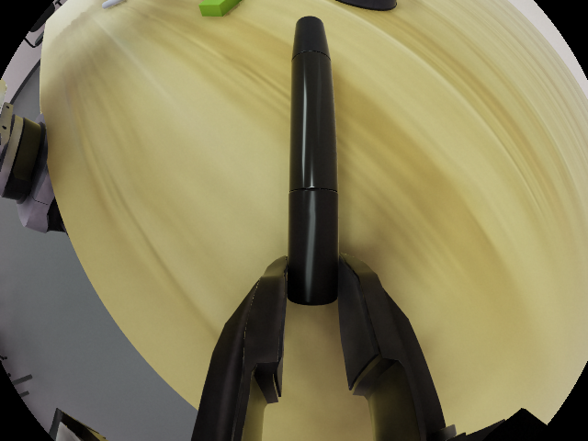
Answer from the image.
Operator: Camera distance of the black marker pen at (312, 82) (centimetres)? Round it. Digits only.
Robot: 7
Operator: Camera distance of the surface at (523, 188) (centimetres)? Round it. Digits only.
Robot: 11
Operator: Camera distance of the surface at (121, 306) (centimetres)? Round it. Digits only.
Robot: 10
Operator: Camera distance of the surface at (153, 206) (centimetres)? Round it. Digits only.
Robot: 11
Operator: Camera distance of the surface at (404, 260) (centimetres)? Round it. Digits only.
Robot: 11
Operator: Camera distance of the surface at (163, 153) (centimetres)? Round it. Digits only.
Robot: 11
